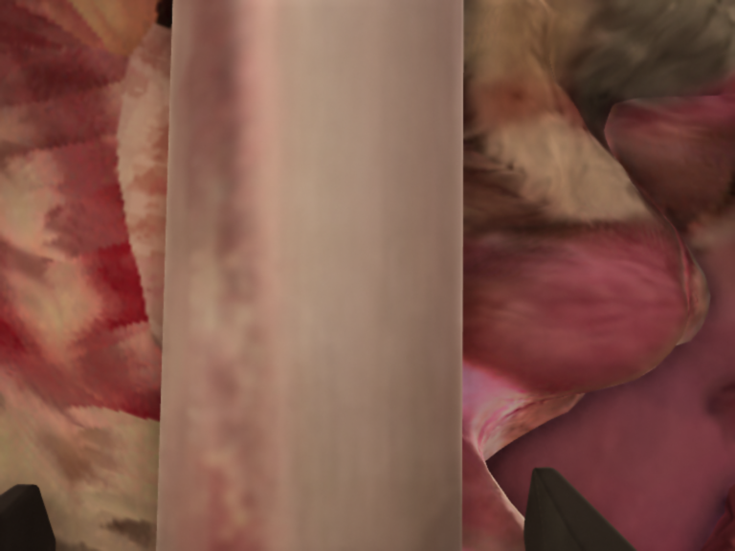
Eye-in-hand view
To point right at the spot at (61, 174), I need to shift 4.1 centimetres to the left and 3.5 centimetres up.
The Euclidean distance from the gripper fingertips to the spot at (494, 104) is 7.7 centimetres.
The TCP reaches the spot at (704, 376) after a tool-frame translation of 8.4 centimetres to the right, 1.3 centimetres down and 4.7 centimetres forward.
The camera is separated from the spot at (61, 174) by 12.7 centimetres.
